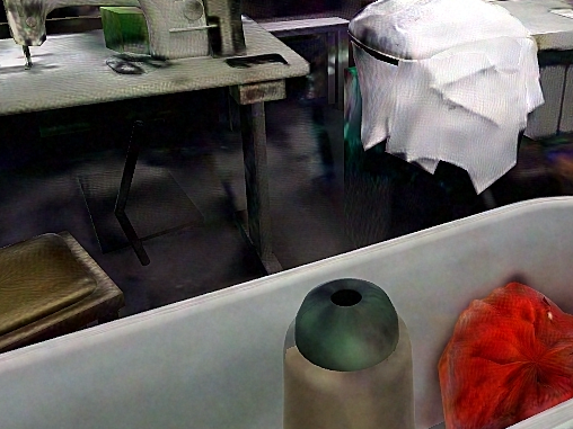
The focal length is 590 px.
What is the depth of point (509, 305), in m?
0.805
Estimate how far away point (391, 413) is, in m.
0.143
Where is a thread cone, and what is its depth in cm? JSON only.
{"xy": [335, 368], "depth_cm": 13.9}
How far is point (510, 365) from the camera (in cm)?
74.0
